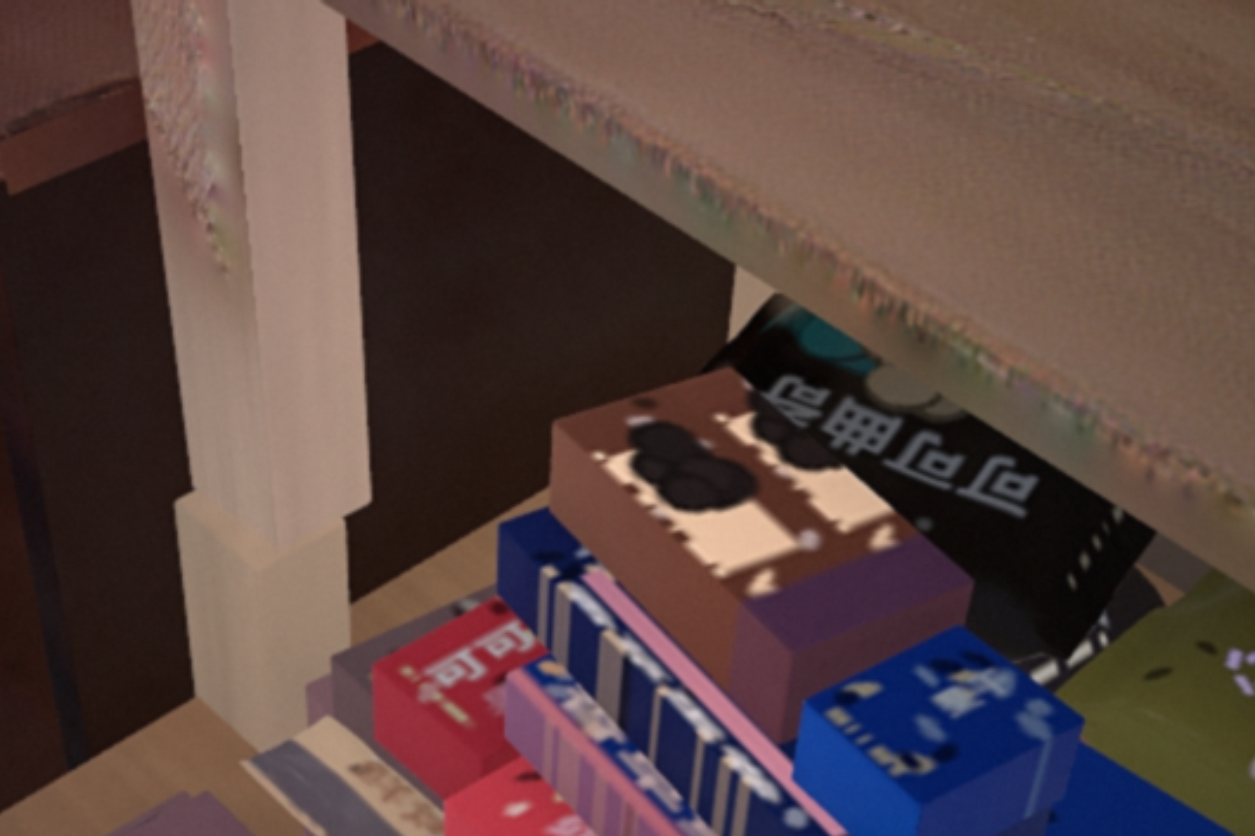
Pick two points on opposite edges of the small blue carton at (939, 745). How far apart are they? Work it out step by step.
True size ~ 5.6 cm
Opposite edges: (821, 809), (1046, 689)
Size in the image = sqrt((1046 - 821)**2 + (809 - 689)**2) = 255 px
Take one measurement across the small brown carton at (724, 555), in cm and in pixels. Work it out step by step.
True size ~ 5.9 cm
Opposite edges: (658, 620), (828, 454)
Size in the image = sqrt((828 - 658)**2 + (620 - 454)**2) = 238 px
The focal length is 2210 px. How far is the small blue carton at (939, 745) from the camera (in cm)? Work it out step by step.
Distance = focal length * true size / size in the image = 2210 * 5.6 / 255 = 48.5 cm
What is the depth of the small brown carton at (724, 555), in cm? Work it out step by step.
Distance = focal length * true size / size in the image = 2210 * 5.9 / 238 = 54.8 cm
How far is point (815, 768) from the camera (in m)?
0.49
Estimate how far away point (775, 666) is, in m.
0.50
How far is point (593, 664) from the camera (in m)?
0.55
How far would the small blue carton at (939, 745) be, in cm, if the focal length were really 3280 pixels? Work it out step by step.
Distance = focal length * true size / size in the image = 3280 * 5.6 / 255 = 72.0 cm
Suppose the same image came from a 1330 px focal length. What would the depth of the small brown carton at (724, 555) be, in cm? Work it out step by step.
Distance = focal length * true size / size in the image = 1330 * 5.9 / 238 = 33.0 cm
